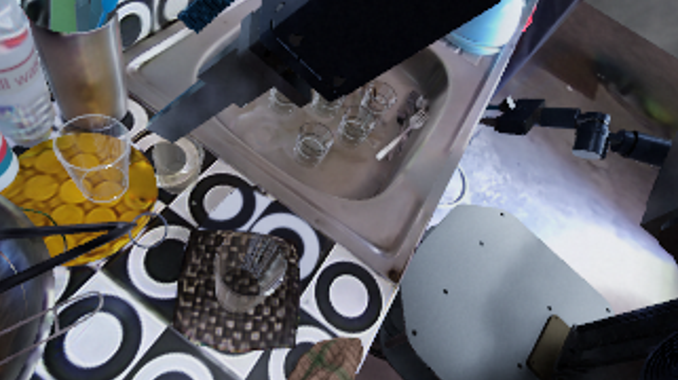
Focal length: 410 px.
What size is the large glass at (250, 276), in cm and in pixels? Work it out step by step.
Physical size ~ 8.0 cm
Edge pixels: (250, 230), (250, 310)
Size in the image = 310 - 230 = 80 px
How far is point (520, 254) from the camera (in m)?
1.130
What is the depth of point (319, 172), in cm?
69.0
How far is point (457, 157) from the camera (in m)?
0.694
